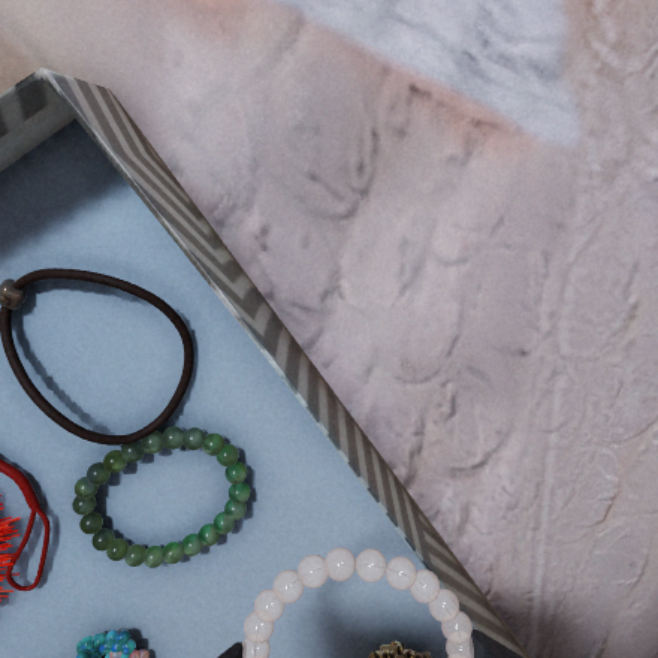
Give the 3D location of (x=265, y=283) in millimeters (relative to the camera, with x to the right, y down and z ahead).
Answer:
(-21, -15, 190)

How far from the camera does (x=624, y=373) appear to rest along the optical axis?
0.663ft

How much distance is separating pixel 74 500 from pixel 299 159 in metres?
0.146

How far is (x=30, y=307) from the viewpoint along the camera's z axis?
0.190 meters

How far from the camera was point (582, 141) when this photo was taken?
176 mm

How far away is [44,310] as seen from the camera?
0.625ft

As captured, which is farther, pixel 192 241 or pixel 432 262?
pixel 432 262

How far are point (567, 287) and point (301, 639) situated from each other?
7.01 inches

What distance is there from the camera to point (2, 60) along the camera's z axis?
0.167 m

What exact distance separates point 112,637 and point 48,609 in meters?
0.030

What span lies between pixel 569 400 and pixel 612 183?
3.05 inches

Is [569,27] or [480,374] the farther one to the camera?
[480,374]

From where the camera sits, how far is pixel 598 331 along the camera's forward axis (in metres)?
0.197

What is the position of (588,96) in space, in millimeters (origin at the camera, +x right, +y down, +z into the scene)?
(80, -72, 172)

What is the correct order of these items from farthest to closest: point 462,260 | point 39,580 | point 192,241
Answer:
point 39,580, point 462,260, point 192,241

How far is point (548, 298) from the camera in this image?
0.632 ft

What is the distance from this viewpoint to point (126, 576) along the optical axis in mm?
227

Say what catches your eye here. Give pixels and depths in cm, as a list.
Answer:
- green bead bracelet (81, 504): 20.5 cm
